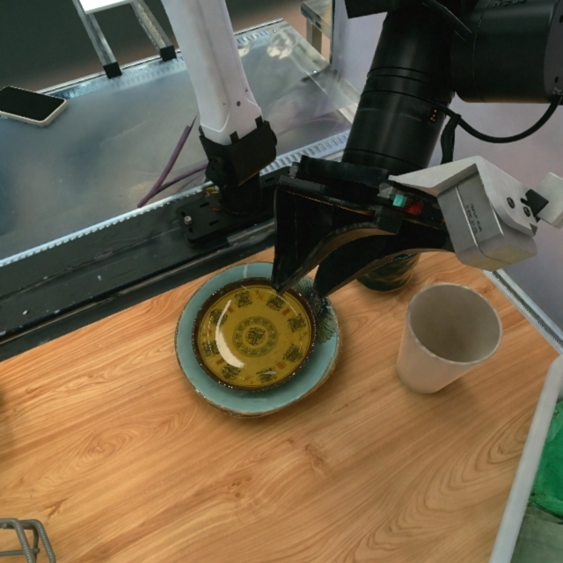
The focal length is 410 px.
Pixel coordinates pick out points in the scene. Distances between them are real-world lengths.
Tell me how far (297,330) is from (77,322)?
311 millimetres

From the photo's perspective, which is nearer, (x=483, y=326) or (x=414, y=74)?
(x=414, y=74)

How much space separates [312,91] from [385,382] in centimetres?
58.1

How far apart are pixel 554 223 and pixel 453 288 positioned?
0.21 meters

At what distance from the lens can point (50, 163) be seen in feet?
2.39

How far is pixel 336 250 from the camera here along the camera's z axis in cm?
33.5

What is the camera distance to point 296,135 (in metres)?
0.73

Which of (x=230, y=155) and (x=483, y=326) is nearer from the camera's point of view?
(x=483, y=326)

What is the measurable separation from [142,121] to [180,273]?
353mm

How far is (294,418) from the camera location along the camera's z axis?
479 millimetres

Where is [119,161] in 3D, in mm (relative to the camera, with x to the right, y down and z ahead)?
(-284, -210, 722)

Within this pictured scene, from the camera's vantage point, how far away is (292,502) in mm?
433

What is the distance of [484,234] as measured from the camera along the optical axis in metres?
0.19

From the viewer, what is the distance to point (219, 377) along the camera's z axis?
0.47 m

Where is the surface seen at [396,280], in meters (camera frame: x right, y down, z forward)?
(0.147, -0.002, 0.530)

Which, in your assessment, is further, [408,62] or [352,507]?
[352,507]

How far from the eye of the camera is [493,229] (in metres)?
0.19
